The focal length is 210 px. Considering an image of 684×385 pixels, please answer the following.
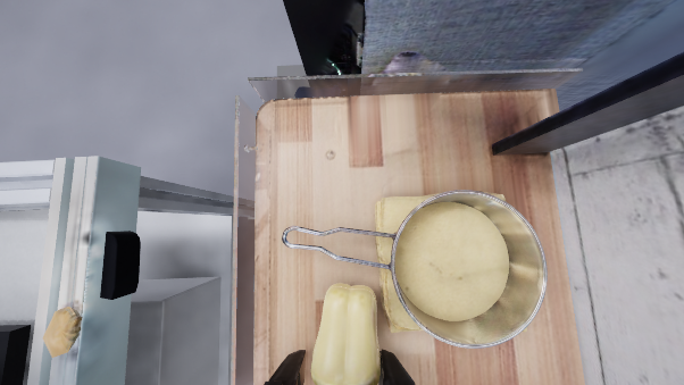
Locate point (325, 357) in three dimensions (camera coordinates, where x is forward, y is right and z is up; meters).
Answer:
(0.127, -0.008, -0.099)

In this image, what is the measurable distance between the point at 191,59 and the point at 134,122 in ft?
0.99

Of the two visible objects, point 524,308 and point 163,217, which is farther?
point 163,217

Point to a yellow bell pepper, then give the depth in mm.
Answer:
(339, 346), 128 mm

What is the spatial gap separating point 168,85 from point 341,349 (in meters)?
1.04

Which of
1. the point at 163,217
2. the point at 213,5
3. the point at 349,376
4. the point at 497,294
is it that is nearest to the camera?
the point at 349,376

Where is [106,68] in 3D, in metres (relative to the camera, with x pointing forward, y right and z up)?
(0.840, -0.860, 0.454)

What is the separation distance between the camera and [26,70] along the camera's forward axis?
0.86 m

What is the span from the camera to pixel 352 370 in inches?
4.82

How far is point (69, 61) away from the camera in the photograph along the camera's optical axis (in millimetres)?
853

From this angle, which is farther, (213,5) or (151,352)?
(213,5)

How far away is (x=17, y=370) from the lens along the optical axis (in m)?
0.17

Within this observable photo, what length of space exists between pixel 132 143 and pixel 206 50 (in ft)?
1.40

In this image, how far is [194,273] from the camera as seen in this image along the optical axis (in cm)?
51.9

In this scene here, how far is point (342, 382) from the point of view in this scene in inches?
4.80

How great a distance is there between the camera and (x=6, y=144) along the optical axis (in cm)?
81.8

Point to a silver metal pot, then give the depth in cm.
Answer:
[523, 236], 14.3 cm

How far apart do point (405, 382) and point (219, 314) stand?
520 millimetres

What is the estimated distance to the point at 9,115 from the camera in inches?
32.86
